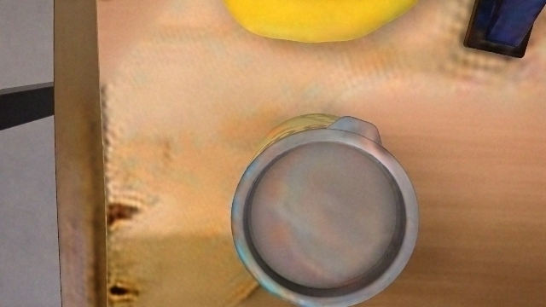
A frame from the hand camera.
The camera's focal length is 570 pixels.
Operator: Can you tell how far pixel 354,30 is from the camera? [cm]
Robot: Approximately 22.1 cm.
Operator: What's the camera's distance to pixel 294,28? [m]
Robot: About 0.220 m from the camera.
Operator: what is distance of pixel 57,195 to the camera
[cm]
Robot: Maybe 27.4 cm.
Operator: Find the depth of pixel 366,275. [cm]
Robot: 21.2 cm.
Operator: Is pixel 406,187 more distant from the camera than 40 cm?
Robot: no
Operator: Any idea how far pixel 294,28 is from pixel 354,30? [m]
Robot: Around 0.023 m, point to point.
